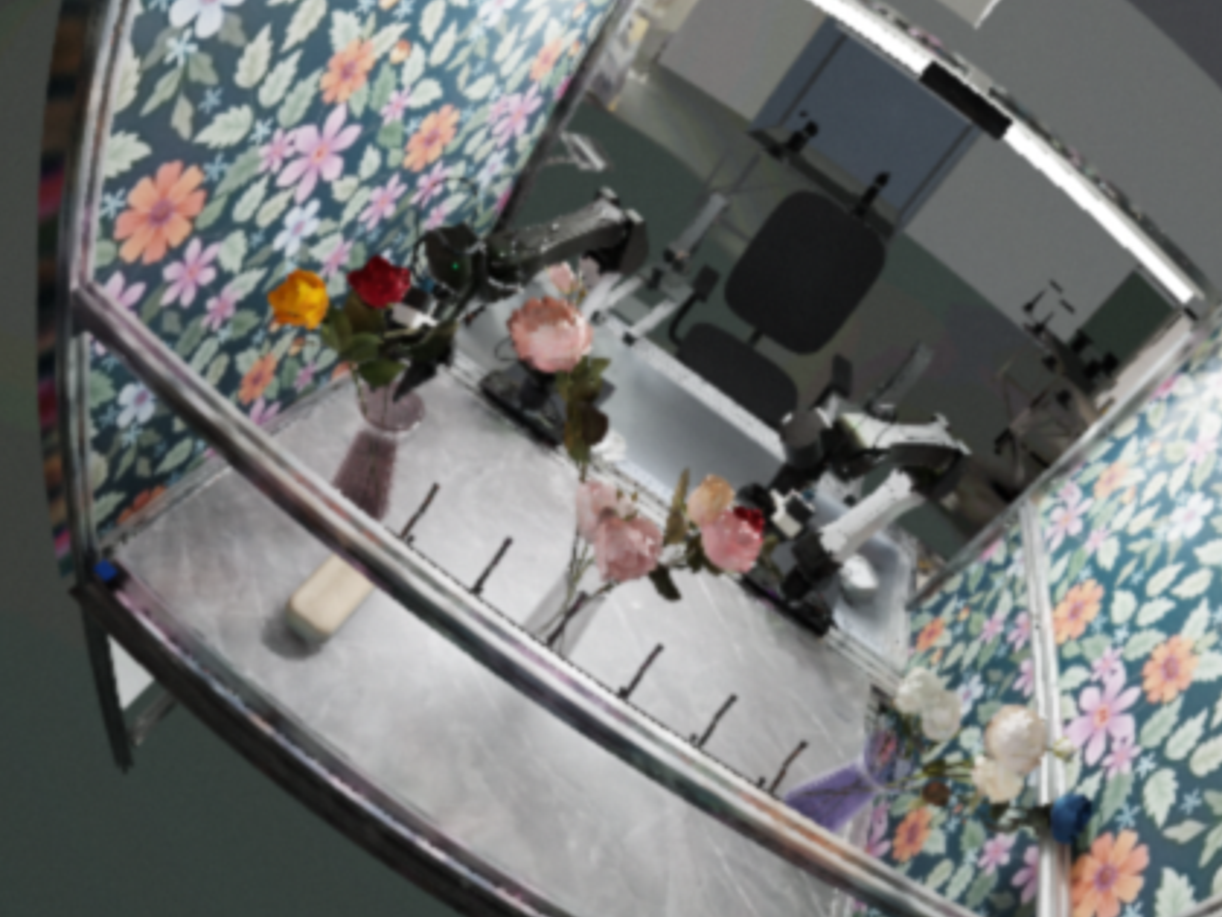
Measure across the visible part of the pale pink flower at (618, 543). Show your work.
Actual span ≈ 9.6 cm
Edge pixels: (617, 581), (620, 489)
Span in the image = √((620 - 617)² + (581 - 489)²) = 92 px
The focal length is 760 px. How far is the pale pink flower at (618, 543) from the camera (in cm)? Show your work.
Distance from the camera = focal length × actual span / span in the image = 760 × 9.6 / 92 = 79.3 cm
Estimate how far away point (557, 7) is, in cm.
101.5
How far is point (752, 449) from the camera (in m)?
1.798
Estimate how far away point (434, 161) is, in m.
1.068
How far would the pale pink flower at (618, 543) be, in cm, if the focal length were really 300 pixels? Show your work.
Distance from the camera = focal length × actual span / span in the image = 300 × 9.6 / 92 = 31.3 cm
